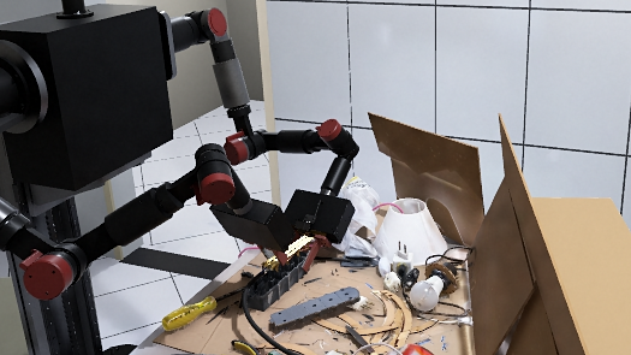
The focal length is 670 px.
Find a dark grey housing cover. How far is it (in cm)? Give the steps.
Location: (326, 306)
Edge pixels: (274, 323), (359, 291)
Span in pixels = √((359 - 274)² + (323 - 291)²) = 91 px
Actual span ≈ 17.4 cm
Distance = focal length · actual span / span in pixels = 670 · 17.4 / 91 = 128.1 cm
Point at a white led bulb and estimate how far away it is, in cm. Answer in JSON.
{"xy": [426, 297], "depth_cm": 124.7}
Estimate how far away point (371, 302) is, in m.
1.286
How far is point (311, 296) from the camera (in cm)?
133.1
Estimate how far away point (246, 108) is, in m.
1.655
